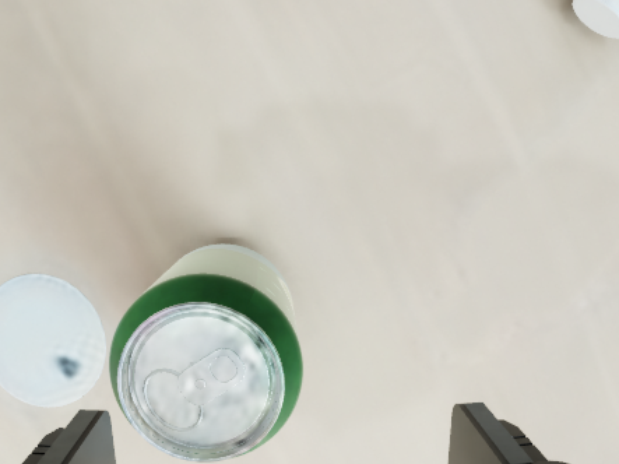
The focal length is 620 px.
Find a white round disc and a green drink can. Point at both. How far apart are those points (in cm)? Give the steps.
White round disc: pixel (46, 364), depth ≈ 29.9 cm
Green drink can: pixel (221, 393), depth ≈ 19.0 cm
Difference in the image plane ≈ 10.1 cm
Depth difference = 29.9 - 19.0 = 10.9 cm
Distance = sqrt(difference in the image plane^2 + depth difference^2) = sqrt(10.1^2 + 10.9^2) = 14.9 cm
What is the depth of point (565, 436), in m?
0.313
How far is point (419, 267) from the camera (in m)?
0.297
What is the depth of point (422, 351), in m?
0.303
